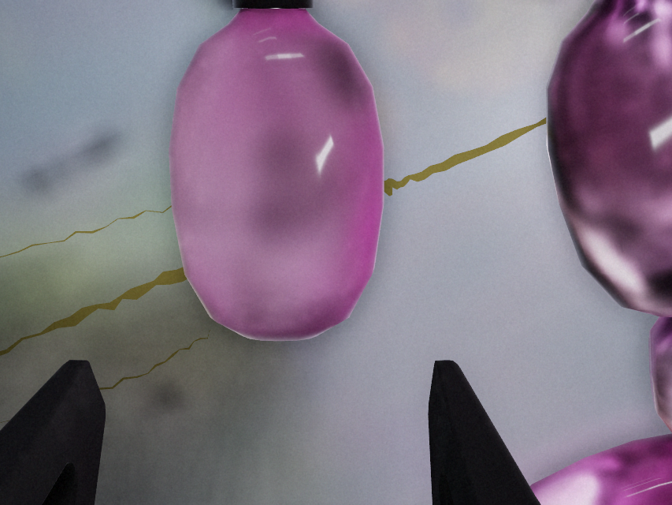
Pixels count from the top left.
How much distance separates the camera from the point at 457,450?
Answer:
94 mm
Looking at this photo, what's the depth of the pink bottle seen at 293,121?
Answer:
129 mm
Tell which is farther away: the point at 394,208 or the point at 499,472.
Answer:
the point at 394,208
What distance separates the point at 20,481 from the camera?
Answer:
92 mm
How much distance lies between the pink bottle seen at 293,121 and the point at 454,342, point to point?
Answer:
64 mm
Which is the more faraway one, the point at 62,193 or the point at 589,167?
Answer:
the point at 62,193
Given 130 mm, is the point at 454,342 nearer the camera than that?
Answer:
no
